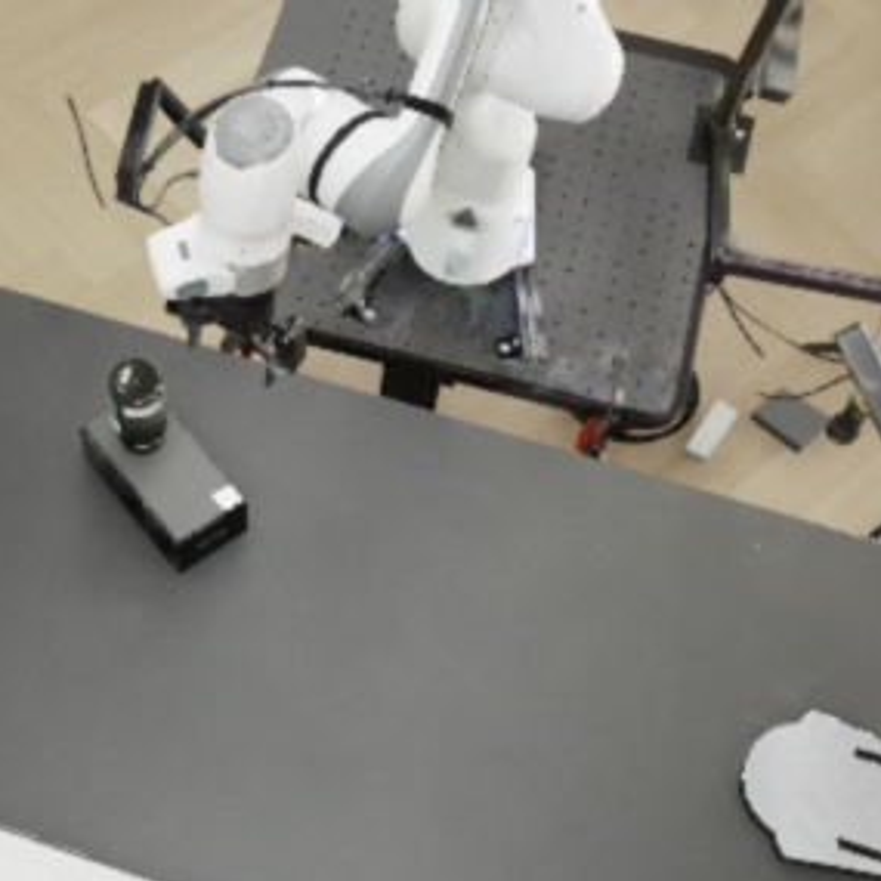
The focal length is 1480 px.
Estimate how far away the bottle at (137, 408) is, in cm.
170.4
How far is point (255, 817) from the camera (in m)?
1.63
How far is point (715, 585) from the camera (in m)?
1.77
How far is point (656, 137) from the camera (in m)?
2.06
